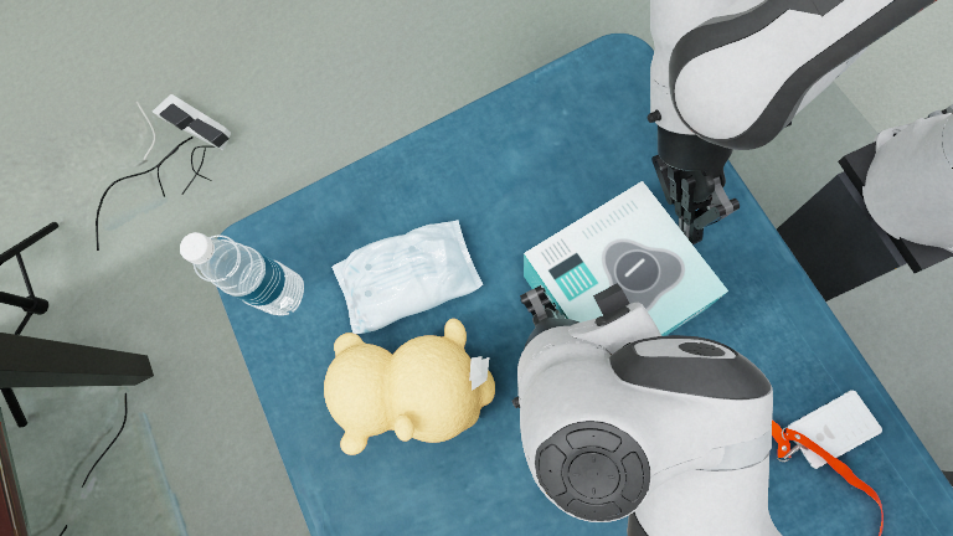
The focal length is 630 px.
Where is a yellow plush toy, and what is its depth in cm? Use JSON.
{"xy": [438, 401], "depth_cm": 69.8}
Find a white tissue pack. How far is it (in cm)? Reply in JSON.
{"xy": [416, 269], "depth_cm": 78.7}
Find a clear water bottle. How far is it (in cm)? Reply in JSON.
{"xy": [277, 285], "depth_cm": 78.7}
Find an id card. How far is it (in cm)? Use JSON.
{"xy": [840, 417], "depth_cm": 74.7}
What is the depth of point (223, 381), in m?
1.601
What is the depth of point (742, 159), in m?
1.590
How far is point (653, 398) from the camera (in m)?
0.413
